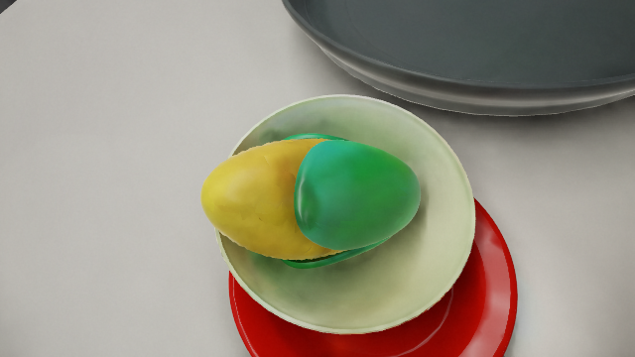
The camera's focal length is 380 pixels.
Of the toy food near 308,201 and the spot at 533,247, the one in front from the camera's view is the toy food near 308,201.
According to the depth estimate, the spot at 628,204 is 5.9 inches from the camera.
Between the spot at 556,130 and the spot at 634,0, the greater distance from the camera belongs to the spot at 634,0.
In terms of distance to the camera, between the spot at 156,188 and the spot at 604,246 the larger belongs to the spot at 156,188.
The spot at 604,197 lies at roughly 6.0 inches from the camera.
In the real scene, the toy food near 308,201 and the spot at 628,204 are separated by 5.4 inches, point to point.
